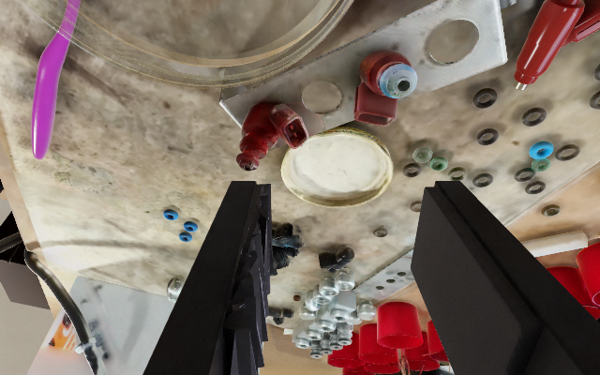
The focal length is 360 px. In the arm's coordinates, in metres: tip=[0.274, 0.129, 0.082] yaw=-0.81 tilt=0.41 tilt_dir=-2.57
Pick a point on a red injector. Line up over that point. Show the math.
Red injector: pixel (397, 77)
Going straight down, the gripper lands at: (343, 55)
Error right in the picture ≈ 0.020 m
Error up in the picture ≈ 0.006 m, after correcting for the viewing angle (in raw pixels, the point is below the landing spot)
Picture right, in the arm's axes = (cos(yaw), sin(yaw)) = (cos(-0.81), sin(-0.81)) = (0.689, -0.724)
Picture up, in the arm's axes = (-sin(yaw), cos(yaw)) = (0.724, 0.689)
Move = error right * picture right + error up * picture up = 0.020 * (0.689, -0.724) + 0.006 * (0.724, 0.689) = (0.018, -0.010) m
New position = tip + move = (0.274, 0.129) + (0.018, -0.010) = (0.292, 0.119) m
Length of the move = sqrt(0.018^2 + (-0.010)^2) = 0.021 m
Lined up before the move (within 0.02 m)? 0.021 >= 0.02, so no
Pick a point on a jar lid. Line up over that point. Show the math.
Jar lid: pixel (340, 176)
Going straight down, the gripper lands at: (343, 55)
Error right in the picture ≈ 0.009 m
Error up in the picture ≈ -0.126 m
Picture right, in the arm's axes = (cos(yaw), sin(yaw)) = (cos(-0.81), sin(-0.81)) = (0.689, -0.724)
Picture up, in the arm's axes = (-sin(yaw), cos(yaw)) = (0.724, 0.689)
Move = error right * picture right + error up * picture up = 0.009 * (0.689, -0.724) + (-0.126) * (0.724, 0.689) = (-0.085, -0.093) m
New position = tip + move = (0.274, 0.129) + (-0.085, -0.093) = (0.189, 0.036) m
Length of the move = sqrt((-0.085)^2 + (-0.093)^2) = 0.126 m
Lined up before the move (within 0.02 m)? 0.126 >= 0.02, so no
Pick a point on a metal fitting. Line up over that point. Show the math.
Metal fitting: pixel (346, 330)
Going straight down, the gripper lands at: (343, 55)
Error right in the picture ≈ 0.039 m
Error up in the picture ≈ -0.399 m
Picture right, in the arm's axes = (cos(yaw), sin(yaw)) = (cos(-0.81), sin(-0.81)) = (0.689, -0.724)
Picture up, in the arm's axes = (-sin(yaw), cos(yaw)) = (0.724, 0.689)
Move = error right * picture right + error up * picture up = 0.039 * (0.689, -0.724) + (-0.399) * (0.724, 0.689) = (-0.262, -0.303) m
New position = tip + move = (0.274, 0.129) + (-0.262, -0.303) = (0.012, -0.174) m
Length of the move = sqrt((-0.262)^2 + (-0.303)^2) = 0.401 m
Lined up before the move (within 0.02 m)? 0.401 >= 0.02, so no
